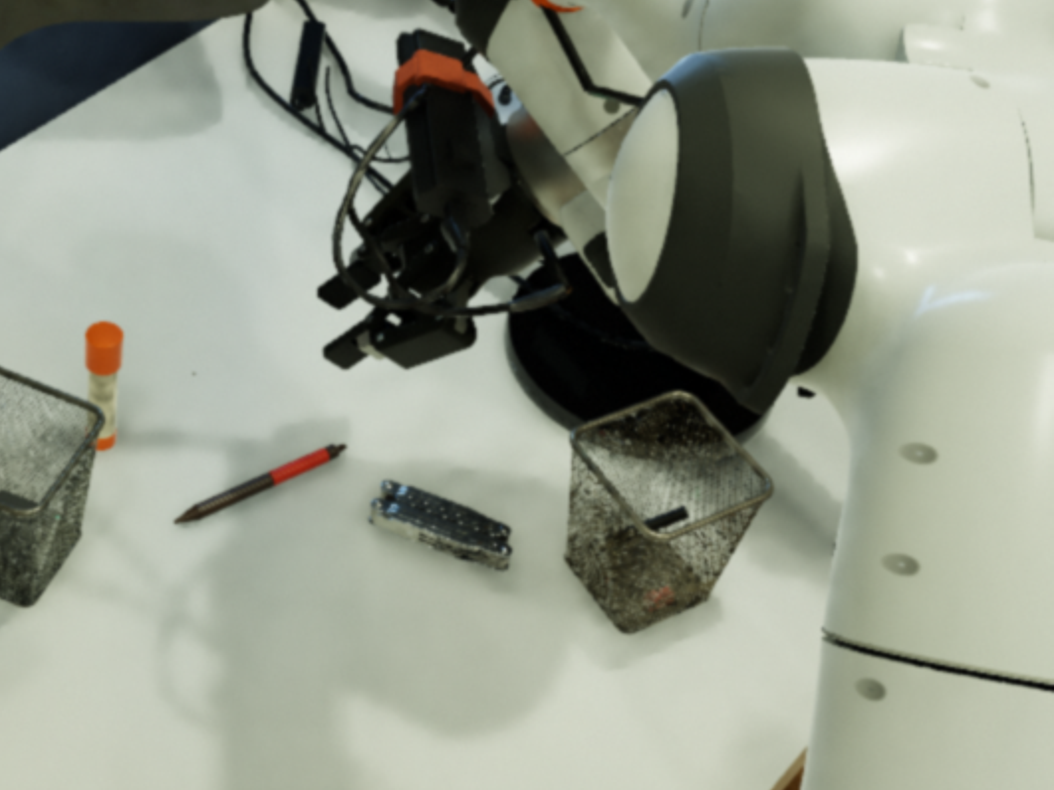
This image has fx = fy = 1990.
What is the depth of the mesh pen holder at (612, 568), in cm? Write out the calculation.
Actual span: about 13.6 cm
Edge pixels: (575, 574), (729, 432)
Apparent span = sqrt((729 - 575)^2 + (574 - 432)^2) = 209 px
Depth = focal length * actual span / apparent span = 1990 * 13.6 / 209 = 129.5 cm
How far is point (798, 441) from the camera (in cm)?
139.2
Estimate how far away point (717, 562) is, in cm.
124.2
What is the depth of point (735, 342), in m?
0.589
